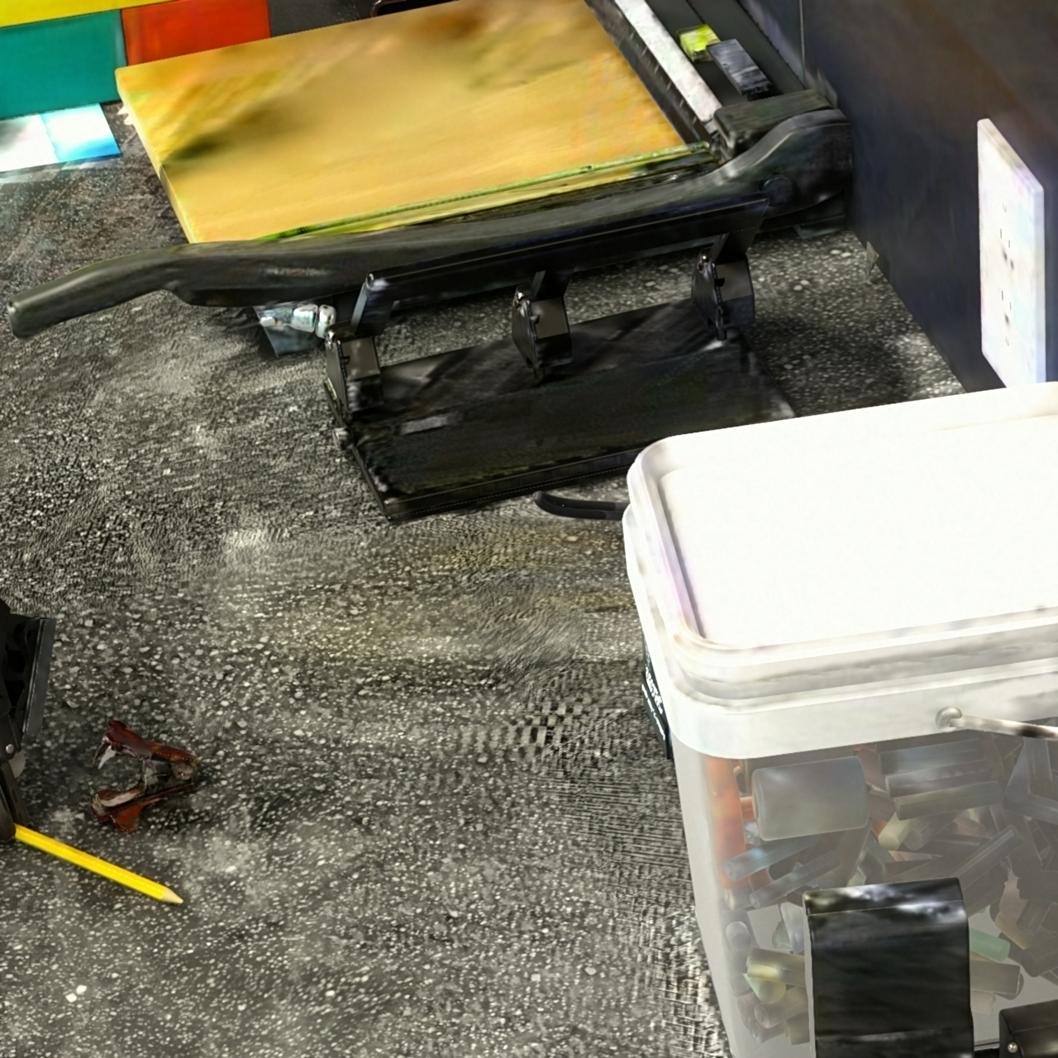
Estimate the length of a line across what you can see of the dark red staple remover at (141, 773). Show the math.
Real size ~ 4.9 cm
Opposite edges: (118, 829), (155, 742)
Size in pixels = sqrt((155 - 118)**2 + (829 - 742)**2) = 95 px
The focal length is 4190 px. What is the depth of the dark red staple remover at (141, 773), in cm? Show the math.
Distance = focal length * real size / size in pixels = 4190 * 4.9 / 95 = 216.1 cm
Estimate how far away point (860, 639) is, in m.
1.79
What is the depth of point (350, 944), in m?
2.05
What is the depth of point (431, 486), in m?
2.36
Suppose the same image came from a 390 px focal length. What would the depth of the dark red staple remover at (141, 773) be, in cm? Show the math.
Distance = focal length * real size / size in pixels = 390 * 4.9 / 95 = 20.1 cm
